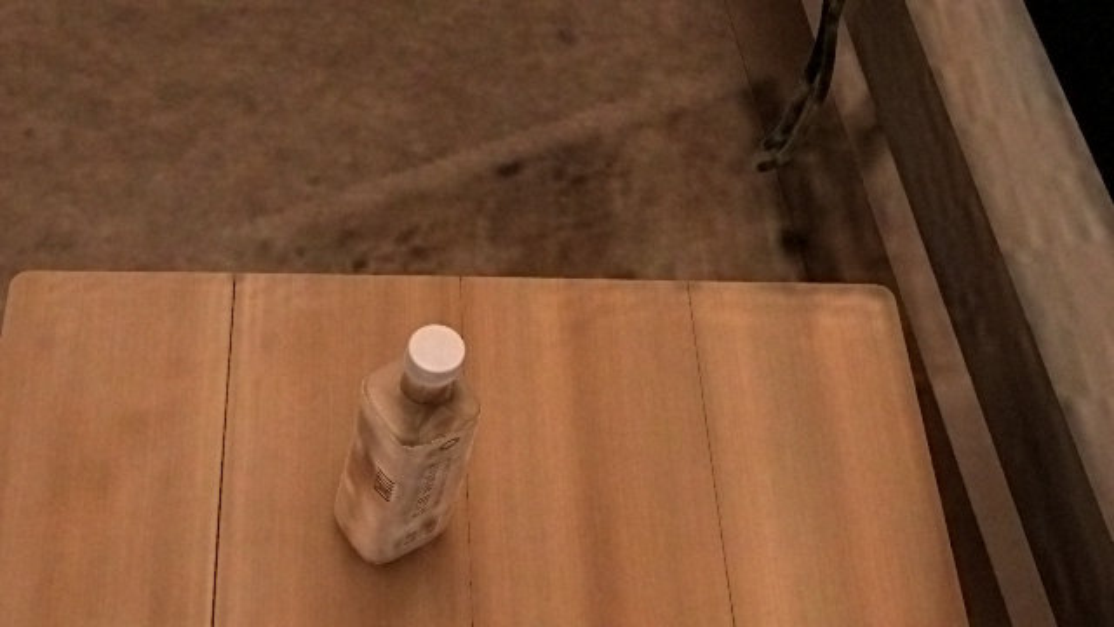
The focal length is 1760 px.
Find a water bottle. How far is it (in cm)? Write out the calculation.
Position in the image: (422, 476)
Endpoints: (350, 450), (462, 479)
Size in pixels = √((462 − 350)² + (479 − 450)²) = 116 px
Real size ≈ 6.8 cm
Depth = focal length × real size / size in pixels = 1760 × 6.8 / 116 = 103.2 cm
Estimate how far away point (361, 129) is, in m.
1.87
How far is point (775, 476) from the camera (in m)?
1.13
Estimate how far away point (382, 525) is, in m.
1.02
